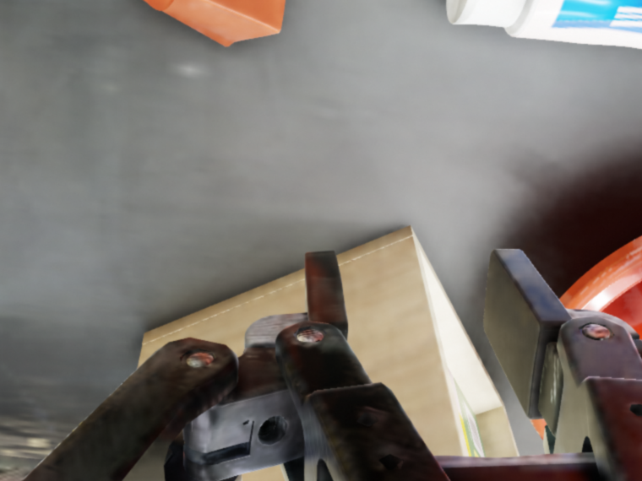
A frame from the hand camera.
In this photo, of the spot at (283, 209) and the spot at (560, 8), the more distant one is the spot at (283, 209).
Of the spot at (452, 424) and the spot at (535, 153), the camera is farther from the spot at (535, 153).
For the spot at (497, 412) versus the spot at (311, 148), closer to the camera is the spot at (311, 148).
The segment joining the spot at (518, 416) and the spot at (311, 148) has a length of 21.1 cm.
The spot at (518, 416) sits 41.3 cm from the camera.
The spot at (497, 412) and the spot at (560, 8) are 23.0 cm apart.
